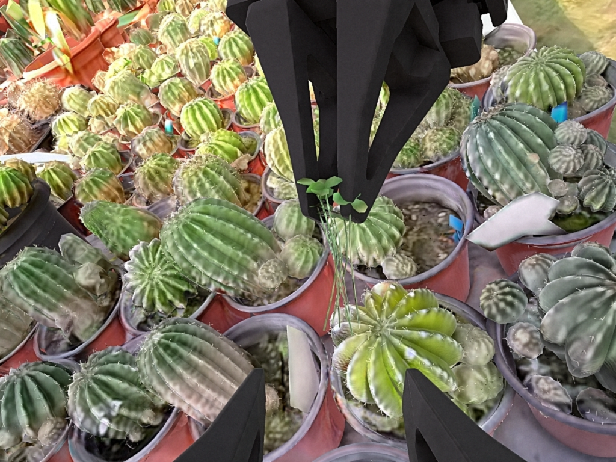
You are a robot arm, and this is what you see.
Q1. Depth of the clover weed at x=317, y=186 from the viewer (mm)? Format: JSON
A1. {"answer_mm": 152}

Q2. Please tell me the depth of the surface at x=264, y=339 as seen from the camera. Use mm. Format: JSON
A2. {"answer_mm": 384}

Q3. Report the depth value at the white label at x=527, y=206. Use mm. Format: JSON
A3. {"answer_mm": 295}

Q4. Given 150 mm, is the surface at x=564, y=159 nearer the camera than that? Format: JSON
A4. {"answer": false}

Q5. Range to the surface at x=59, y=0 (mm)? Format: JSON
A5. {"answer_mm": 1003}

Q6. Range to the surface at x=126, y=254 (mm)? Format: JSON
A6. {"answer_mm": 503}

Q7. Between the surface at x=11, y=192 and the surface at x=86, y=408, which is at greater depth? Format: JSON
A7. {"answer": "surface at x=11, y=192"}

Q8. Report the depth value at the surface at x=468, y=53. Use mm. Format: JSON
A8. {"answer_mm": 178}

